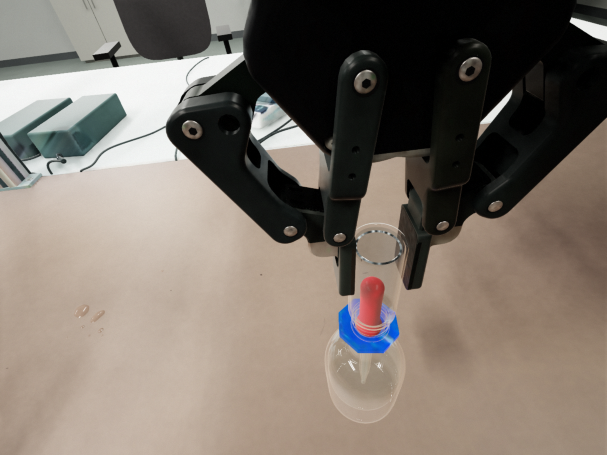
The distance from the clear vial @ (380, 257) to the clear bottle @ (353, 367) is 10 cm.
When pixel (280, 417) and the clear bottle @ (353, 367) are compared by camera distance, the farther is pixel (280, 417).
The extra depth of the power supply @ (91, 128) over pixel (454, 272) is 32 cm.
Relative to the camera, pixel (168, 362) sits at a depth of 29 cm.
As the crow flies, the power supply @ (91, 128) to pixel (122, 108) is 13 cm.
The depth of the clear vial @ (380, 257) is 13 cm.
